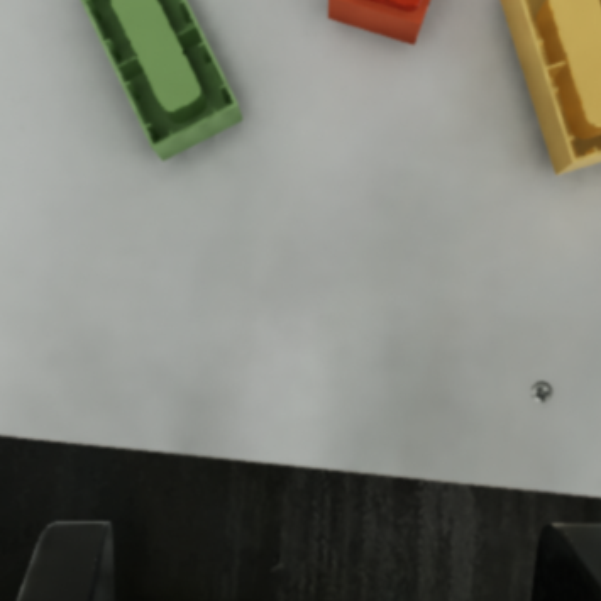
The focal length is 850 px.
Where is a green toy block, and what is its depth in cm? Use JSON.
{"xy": [136, 4], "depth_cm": 28.4}
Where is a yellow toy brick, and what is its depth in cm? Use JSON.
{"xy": [578, 112], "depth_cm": 27.1}
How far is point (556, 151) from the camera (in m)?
0.276
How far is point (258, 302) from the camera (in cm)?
29.9
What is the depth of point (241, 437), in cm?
29.8
